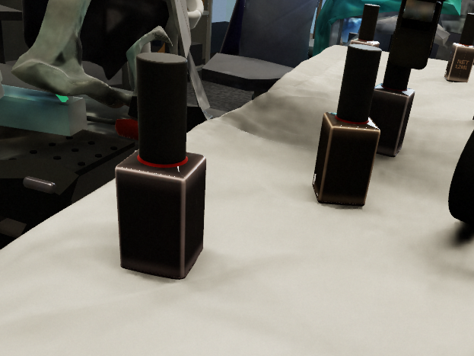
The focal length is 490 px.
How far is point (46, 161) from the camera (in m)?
0.313
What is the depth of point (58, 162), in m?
0.452
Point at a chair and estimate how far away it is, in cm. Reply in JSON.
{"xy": [244, 77], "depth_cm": 208.2}
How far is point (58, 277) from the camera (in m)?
0.182
